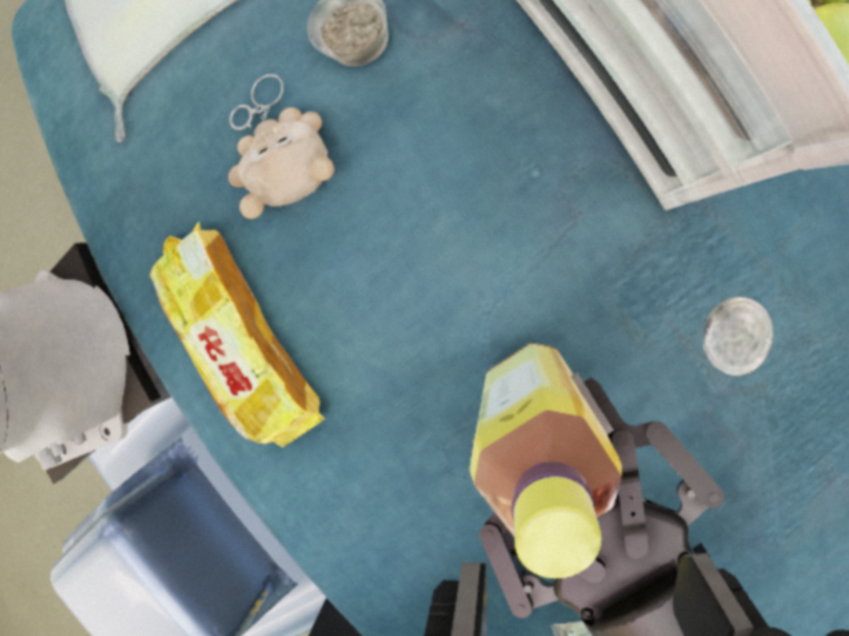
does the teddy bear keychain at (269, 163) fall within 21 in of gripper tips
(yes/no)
yes

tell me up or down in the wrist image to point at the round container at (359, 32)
up

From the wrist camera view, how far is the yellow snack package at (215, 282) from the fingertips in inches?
roughly 13.2 in

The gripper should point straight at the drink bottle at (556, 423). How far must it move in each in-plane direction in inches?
left by 0.1 in, up by 0.9 in

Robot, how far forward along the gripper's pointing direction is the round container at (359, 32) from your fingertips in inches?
roughly 9.4 in

